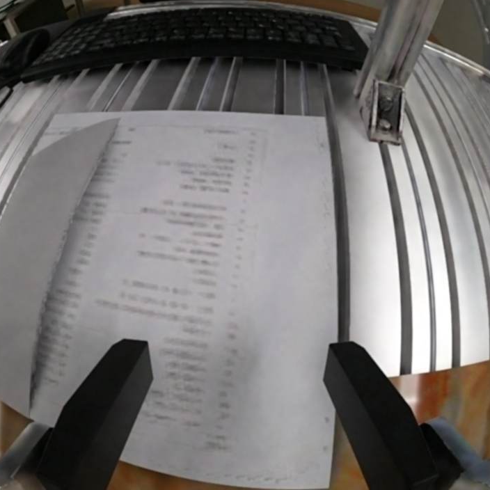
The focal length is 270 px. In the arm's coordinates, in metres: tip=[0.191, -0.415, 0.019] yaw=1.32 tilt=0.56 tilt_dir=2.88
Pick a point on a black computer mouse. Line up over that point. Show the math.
Black computer mouse: pixel (24, 47)
Going straight down, the gripper lands at: (236, 359)
Offset right in the image ~ -0.273 m
Offset up in the image ~ 0.307 m
Image right, in the arm's axes = (cos(yaw), sin(yaw)) = (cos(1.32), sin(1.32)) = (0.248, 0.969)
Image up, in the arm's axes = (-sin(yaw), cos(yaw)) = (-0.969, 0.248)
Move = offset right * image right + offset up * image up = -0.273 * (0.248, 0.969) + 0.307 * (-0.969, 0.248) = (-0.365, -0.188) m
Goal = tip + move = (0.191, -0.415) + (-0.365, -0.188) = (-0.174, -0.603) m
Distance to move = sqrt((-0.365)**2 + (-0.188)**2) = 0.411 m
Already lined up (within 0.02 m)? 0.411 >= 0.02, so no
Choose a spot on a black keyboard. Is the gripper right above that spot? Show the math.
Black keyboard: pixel (65, 54)
Going straight down, the gripper lands at: (236, 359)
Offset right in the image ~ -0.179 m
Offset up in the image ~ 0.258 m
Image right, in the arm's axes = (cos(yaw), sin(yaw)) = (cos(1.32), sin(1.32)) = (0.248, 0.969)
Image up, in the arm's axes = (-sin(yaw), cos(yaw)) = (-0.969, 0.248)
Move = offset right * image right + offset up * image up = -0.179 * (0.248, 0.969) + 0.258 * (-0.969, 0.248) = (-0.294, -0.109) m
Goal = tip + move = (0.191, -0.415) + (-0.294, -0.109) = (-0.103, -0.524) m
Distance to move = sqrt((-0.294)**2 + (-0.109)**2) = 0.314 m
Lined up (within 0.02 m)? 0.314 >= 0.02, so no
